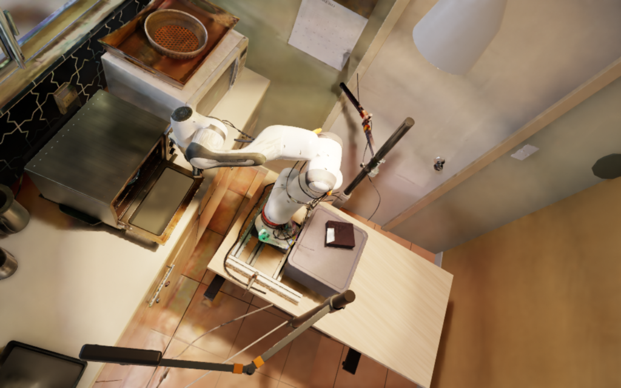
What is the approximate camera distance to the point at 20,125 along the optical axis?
4.156 ft

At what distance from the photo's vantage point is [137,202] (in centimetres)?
142.4

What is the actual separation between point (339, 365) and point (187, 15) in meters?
2.242

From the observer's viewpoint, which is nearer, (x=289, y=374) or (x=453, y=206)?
(x=289, y=374)

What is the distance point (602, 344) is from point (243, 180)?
7.493 ft

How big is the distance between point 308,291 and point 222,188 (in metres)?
0.928

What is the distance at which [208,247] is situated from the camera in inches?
96.02

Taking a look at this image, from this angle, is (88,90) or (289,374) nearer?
(88,90)

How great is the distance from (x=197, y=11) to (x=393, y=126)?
117.8 cm

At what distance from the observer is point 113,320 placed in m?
1.285

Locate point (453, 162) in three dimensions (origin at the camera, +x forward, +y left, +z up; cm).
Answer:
(212.2, -85.8, 18.8)

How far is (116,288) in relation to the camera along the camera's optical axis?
1333 mm

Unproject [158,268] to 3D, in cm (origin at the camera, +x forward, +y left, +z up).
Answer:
(141.1, 60.7, -29.7)

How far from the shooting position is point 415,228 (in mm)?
2818

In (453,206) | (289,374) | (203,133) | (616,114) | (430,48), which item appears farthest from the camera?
(453,206)

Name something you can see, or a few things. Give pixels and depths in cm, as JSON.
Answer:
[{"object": "round brown bowl", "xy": [188, 32], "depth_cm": 157.4}, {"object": "dark maroon block", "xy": [345, 236], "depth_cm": 163.5}]

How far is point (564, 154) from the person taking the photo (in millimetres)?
1805

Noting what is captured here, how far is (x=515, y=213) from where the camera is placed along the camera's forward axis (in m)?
2.289
